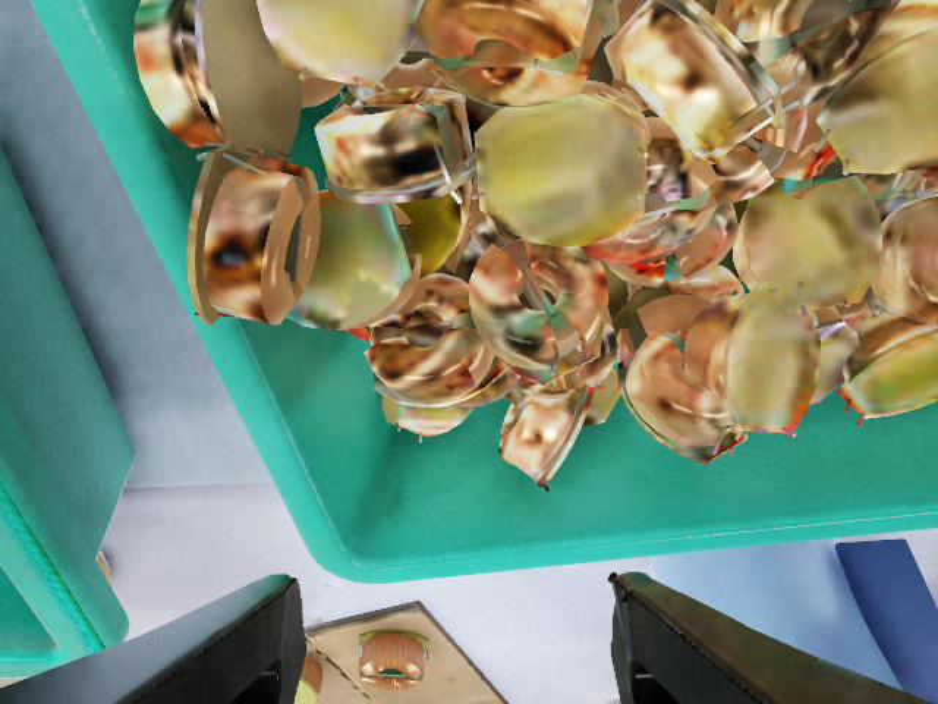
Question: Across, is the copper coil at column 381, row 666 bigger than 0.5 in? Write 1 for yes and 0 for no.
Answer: 1

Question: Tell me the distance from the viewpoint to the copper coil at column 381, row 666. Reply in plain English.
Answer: The copper coil at column 381, row 666 sits about 11.6 in away.

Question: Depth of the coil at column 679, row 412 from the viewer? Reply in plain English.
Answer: It's about 5.9 in away.

